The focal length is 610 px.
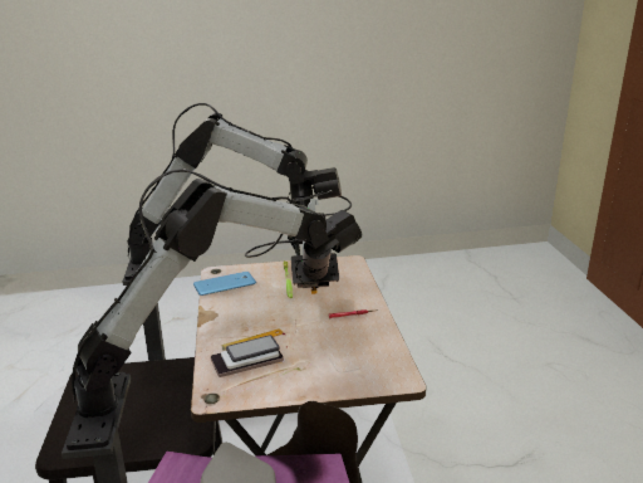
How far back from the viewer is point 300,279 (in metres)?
1.280

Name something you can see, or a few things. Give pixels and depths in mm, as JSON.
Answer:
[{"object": "blue slab", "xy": [205, 287], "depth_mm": 1569}, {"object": "white phone", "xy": [232, 366], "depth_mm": 1249}]

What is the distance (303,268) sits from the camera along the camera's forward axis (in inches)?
52.09

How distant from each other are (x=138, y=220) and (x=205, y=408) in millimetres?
629

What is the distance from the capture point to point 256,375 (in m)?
1.244

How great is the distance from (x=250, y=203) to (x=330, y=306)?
0.463 meters

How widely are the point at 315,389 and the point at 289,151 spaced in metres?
0.621

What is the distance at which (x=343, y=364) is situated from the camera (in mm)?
1276

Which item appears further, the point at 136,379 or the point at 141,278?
the point at 136,379

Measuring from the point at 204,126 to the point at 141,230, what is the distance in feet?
1.103

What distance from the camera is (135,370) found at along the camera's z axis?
5.552 ft

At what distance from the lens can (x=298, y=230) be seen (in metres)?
1.189

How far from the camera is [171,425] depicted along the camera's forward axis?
4.875ft

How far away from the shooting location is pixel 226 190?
111.5 centimetres

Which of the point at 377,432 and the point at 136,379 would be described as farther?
the point at 136,379

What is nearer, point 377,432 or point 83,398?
point 83,398

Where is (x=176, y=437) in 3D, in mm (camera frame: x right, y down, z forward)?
(-342, 460, 1450)

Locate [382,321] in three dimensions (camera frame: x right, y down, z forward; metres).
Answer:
(0.141, 0.185, 1.428)
